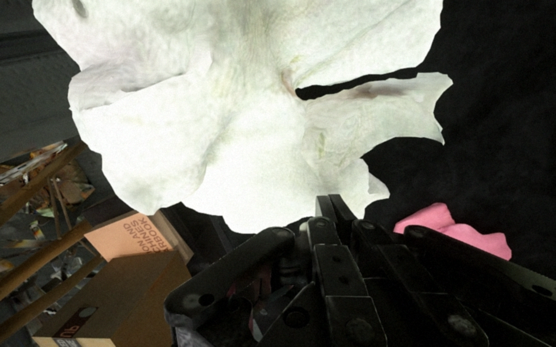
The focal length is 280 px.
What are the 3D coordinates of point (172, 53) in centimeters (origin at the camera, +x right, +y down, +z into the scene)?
(-5.3, -6.0, 14.1)

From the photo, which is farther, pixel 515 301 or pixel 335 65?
pixel 335 65

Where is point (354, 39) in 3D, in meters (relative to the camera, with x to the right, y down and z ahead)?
(0.044, -0.076, 0.160)

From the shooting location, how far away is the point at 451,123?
0.623 feet

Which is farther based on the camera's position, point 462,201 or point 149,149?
point 462,201

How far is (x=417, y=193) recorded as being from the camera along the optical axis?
0.709ft

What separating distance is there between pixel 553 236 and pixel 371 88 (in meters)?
0.194

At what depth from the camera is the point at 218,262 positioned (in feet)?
0.330

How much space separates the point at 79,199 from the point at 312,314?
1.798 meters

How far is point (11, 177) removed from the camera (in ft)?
3.744

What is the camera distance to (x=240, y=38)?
0.129 metres

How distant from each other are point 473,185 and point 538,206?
4.7 cm

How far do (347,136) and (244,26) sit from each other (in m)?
0.069

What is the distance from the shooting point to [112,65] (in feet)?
0.510

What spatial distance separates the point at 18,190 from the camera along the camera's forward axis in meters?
1.519

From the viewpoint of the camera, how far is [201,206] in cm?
24.1

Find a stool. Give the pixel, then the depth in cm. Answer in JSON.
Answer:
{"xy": [29, 313], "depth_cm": 92.6}

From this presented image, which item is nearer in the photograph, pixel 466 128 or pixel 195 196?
pixel 466 128
